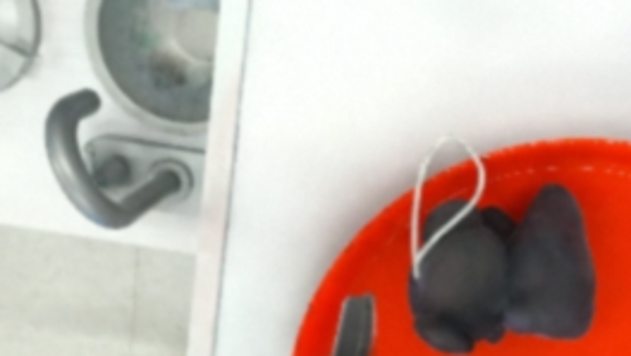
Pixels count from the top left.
The difference in camera distance, the spot at (323,154) minus the dark toy at (462,295), is 4.1 cm.
The camera is separated from the spot at (503,125) by 21.6 cm.
Weighing the spot at (225,280) against the toy faucet at (154,175) for camera distance, the nearer is the spot at (225,280).
The spot at (347,134) has a depth from the camera of 22.4 cm.
The segment joining the dark toy at (462,295) and the toy faucet at (154,175) has a length of 46.4 cm.
In this image, the depth of the spot at (151,347) is roughly 118.3 cm.
The distance from the camera to the spot at (264,330) is 24.4 cm.
